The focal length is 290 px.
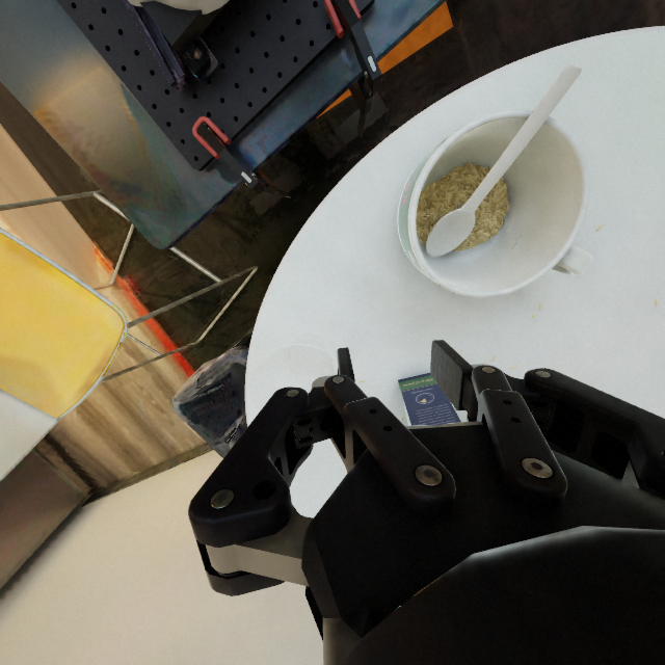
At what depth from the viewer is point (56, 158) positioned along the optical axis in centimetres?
122.0

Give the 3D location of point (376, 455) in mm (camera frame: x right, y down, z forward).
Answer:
(12, 33, 79)

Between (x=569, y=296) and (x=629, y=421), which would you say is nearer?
(x=629, y=421)

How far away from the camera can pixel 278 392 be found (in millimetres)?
115

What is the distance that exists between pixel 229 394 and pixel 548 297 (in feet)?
2.73

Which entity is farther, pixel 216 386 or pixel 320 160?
pixel 320 160

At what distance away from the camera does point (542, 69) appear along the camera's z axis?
0.779 ft

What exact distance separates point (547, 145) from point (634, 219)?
15.4cm

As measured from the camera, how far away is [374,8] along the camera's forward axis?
35.7 centimetres

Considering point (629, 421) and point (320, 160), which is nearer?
point (629, 421)

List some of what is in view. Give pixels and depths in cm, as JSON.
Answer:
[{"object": "seat", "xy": [72, 335], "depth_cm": 65.2}, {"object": "white spoon", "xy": [459, 231], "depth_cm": 26.0}]

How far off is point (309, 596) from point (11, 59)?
2.187ft

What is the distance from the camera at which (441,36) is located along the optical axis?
1.03 meters

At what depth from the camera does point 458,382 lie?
13.2 centimetres

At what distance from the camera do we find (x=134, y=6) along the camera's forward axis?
13.28 inches

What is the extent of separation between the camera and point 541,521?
0.06 meters

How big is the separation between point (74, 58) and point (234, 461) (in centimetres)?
58.1

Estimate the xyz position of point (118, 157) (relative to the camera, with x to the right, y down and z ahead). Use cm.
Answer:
(-30.6, -25.1, 42.3)
